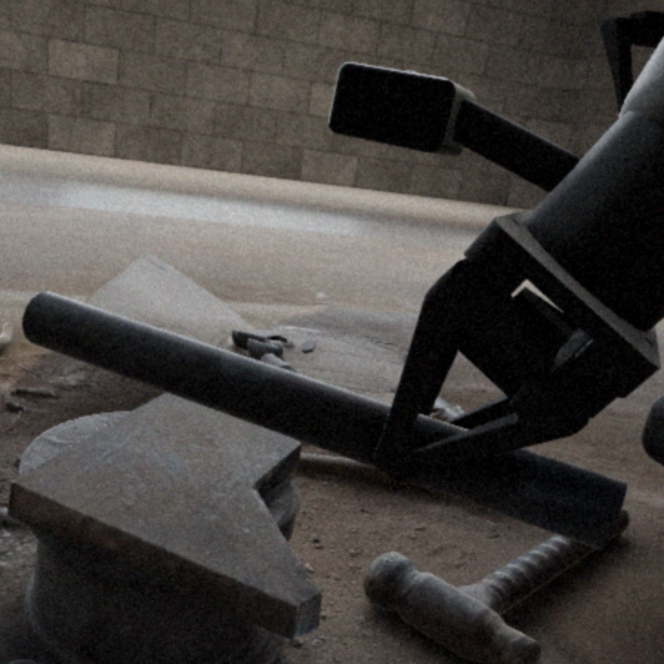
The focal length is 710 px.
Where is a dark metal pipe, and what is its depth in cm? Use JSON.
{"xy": [163, 354], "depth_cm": 31.9}
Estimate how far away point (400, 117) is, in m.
0.237
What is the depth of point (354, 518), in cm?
61.0
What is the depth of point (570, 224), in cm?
22.3
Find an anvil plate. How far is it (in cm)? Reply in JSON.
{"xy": [164, 479], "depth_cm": 36.6}
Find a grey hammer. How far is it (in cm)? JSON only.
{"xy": [405, 589], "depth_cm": 45.8}
